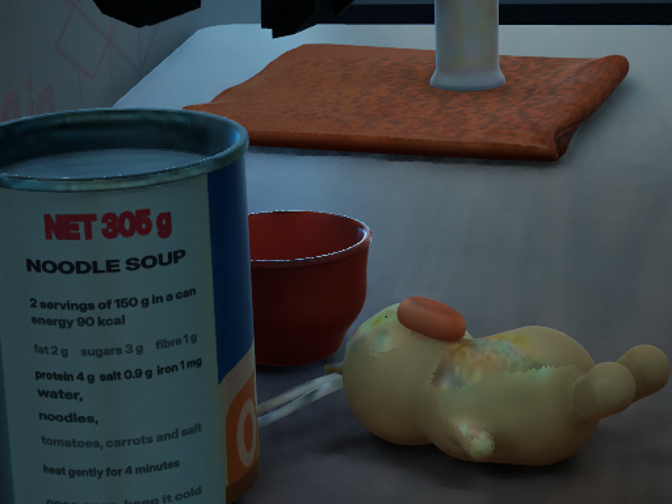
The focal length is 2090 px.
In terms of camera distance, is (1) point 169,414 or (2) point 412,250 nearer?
(1) point 169,414

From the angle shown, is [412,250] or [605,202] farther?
[605,202]

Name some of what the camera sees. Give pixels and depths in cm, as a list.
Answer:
- yellow toy animal (398,352): 47.0 cm
- white cylinder (457,63): 80.1 cm
- orange cloth (335,108): 78.3 cm

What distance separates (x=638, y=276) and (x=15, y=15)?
0.819ft

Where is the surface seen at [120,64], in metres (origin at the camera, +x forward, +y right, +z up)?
(0.859, -0.089, 0.077)

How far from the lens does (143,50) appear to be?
2.941 ft

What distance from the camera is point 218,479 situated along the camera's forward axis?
452 mm

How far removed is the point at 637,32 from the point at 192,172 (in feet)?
1.778

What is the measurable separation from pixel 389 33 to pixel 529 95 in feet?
0.578

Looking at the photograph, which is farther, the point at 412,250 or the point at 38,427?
the point at 412,250

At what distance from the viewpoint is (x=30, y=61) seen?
742 mm

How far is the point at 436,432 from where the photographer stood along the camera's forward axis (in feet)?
1.536

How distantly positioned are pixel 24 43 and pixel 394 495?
326 millimetres

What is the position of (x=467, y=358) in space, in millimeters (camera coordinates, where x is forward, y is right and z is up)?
(467, 30, -24)

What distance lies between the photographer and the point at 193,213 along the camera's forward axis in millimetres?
433

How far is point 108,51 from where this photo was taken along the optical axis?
0.841 m

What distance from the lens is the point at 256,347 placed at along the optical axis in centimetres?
53.4

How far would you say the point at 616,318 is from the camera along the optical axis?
0.568 meters
